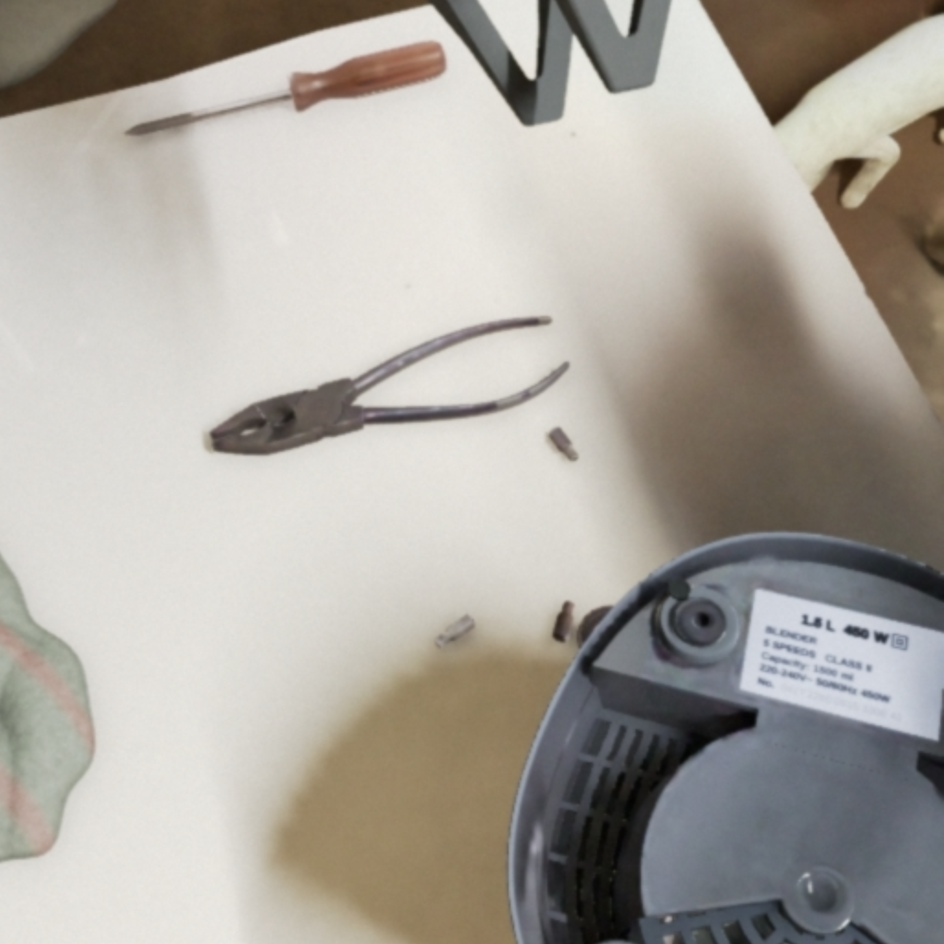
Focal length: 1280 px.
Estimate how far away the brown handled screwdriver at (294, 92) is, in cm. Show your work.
True size ≈ 18.8 cm
Edges: (125, 133), (445, 56)
Apparent size = √((445 − 125)² + (133 − 56)²) = 329 px
Distance = focal length × true size ÷ apparent size = 1280 × 18.8 ÷ 329 = 73.1 cm
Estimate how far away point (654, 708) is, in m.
0.40
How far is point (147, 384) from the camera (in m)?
0.65
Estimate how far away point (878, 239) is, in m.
1.70
